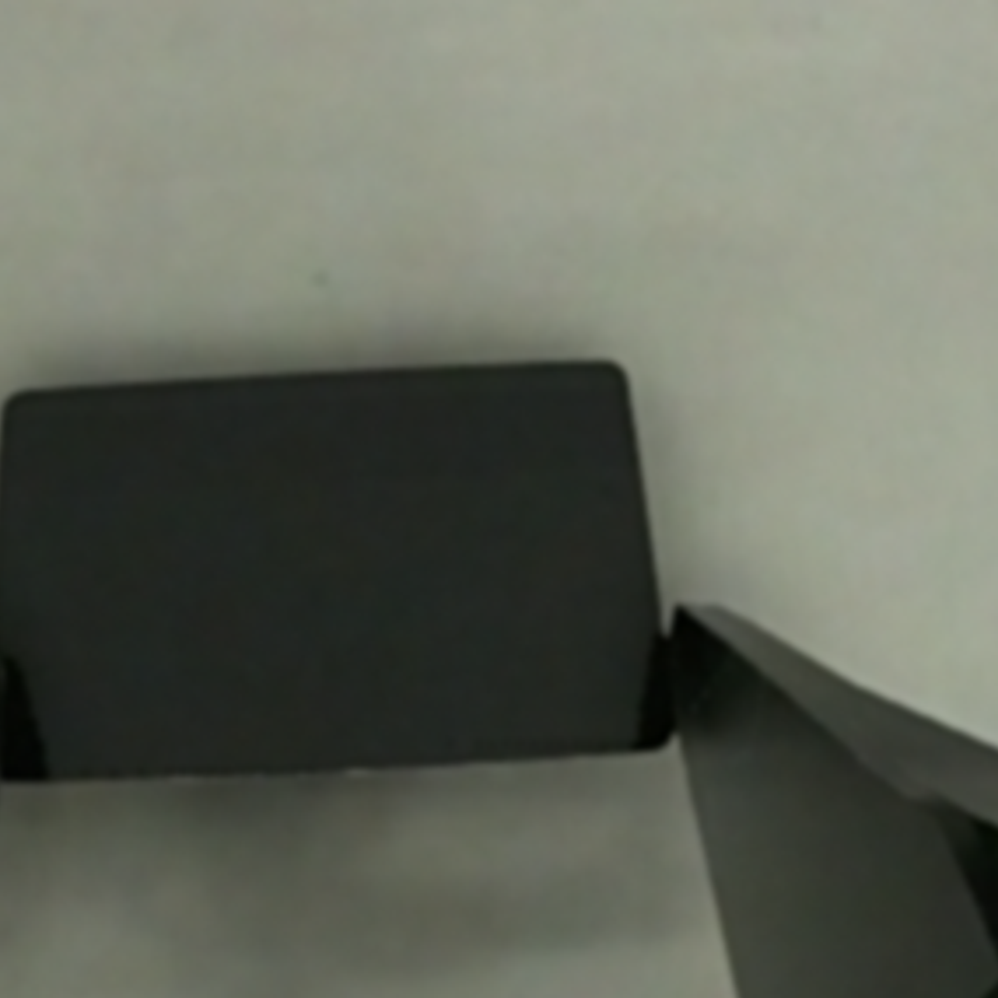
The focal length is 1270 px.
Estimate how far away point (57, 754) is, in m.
0.15
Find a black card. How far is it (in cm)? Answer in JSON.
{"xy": [337, 639], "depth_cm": 15.6}
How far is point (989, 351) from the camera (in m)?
0.18
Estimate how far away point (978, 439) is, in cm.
18.4
